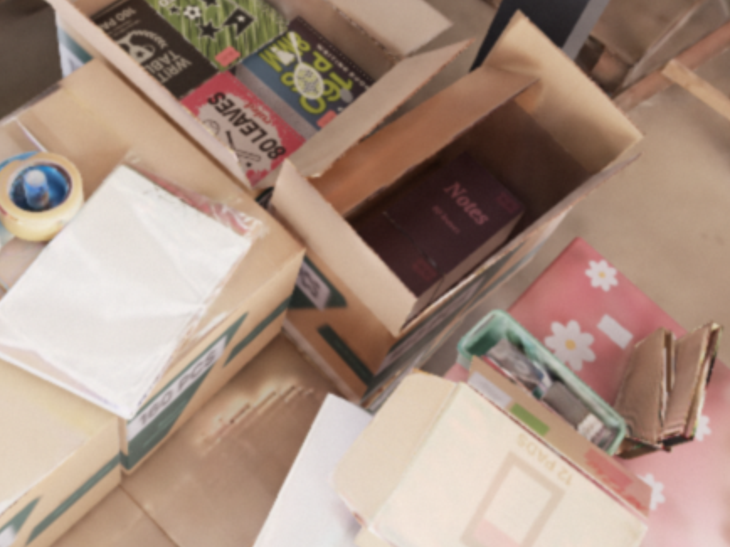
the white flat packet @ (155, 290) maximum length (metres) = 0.31
Distance (the small carton @ (443, 443), the white flat packet @ (155, 290)) (metres) = 0.41
the white flat packet @ (155, 290)_width (metres) = 0.21
